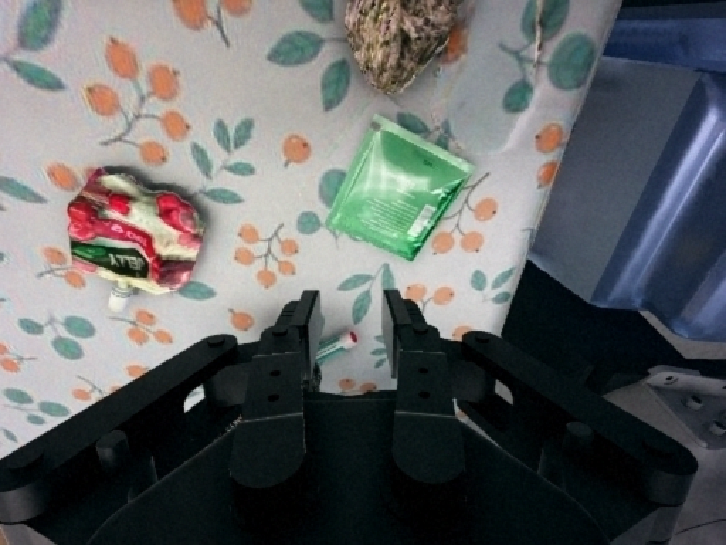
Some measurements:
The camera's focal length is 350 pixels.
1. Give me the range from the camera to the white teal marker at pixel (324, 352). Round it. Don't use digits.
Fifteen inches
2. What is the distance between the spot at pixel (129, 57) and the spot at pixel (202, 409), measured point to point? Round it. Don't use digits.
Ten inches
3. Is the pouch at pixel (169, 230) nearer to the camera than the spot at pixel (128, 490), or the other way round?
The spot at pixel (128, 490)
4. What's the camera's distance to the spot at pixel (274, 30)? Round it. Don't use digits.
Nine inches
